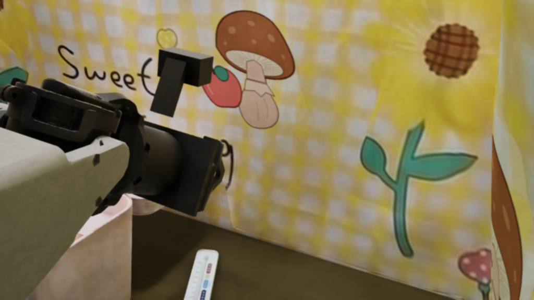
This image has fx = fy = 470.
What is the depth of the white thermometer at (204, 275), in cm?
58.8
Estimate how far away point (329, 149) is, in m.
0.599
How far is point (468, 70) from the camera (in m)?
0.519
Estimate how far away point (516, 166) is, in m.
0.207
